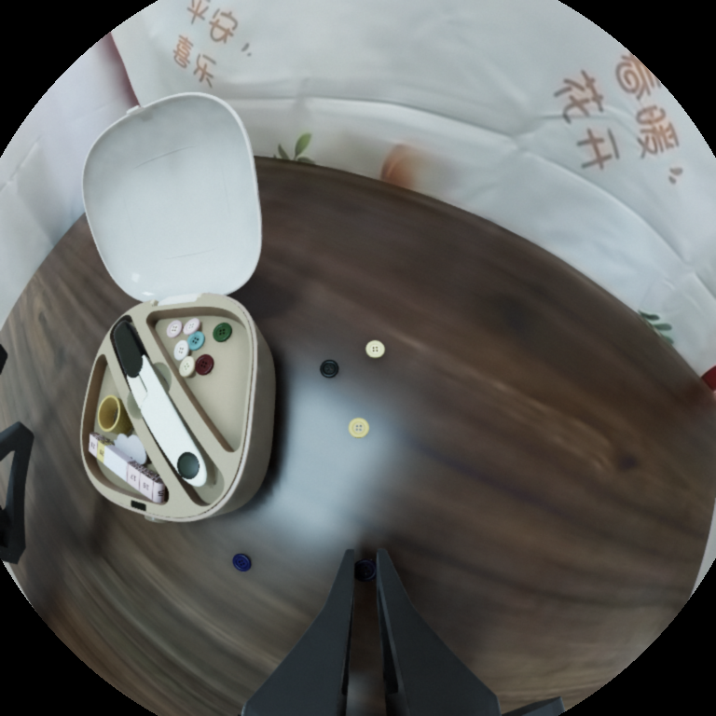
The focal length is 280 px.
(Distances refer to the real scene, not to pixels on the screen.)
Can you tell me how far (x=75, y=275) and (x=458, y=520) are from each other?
1.467ft

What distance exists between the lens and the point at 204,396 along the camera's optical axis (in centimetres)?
12.2

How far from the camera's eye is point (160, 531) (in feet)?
0.397

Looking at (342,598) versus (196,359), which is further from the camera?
(196,359)

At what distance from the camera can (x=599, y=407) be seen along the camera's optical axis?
152mm

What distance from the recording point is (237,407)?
0.120 metres

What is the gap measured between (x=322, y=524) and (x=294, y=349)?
0.337 feet

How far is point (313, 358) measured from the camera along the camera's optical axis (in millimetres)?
167

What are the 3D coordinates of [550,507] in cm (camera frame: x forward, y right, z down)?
(12.8, 11.8, 9.2)

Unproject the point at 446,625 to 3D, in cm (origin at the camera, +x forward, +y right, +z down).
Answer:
(10.3, 5.0, 15.0)

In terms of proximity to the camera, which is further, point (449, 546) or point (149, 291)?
point (149, 291)

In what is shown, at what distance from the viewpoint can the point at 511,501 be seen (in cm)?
13.2

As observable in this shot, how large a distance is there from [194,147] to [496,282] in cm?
21.6

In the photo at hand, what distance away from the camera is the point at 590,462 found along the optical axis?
137mm

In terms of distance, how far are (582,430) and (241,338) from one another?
0.220 metres

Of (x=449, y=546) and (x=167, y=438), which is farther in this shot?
(x=449, y=546)

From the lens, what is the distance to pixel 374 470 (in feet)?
0.465
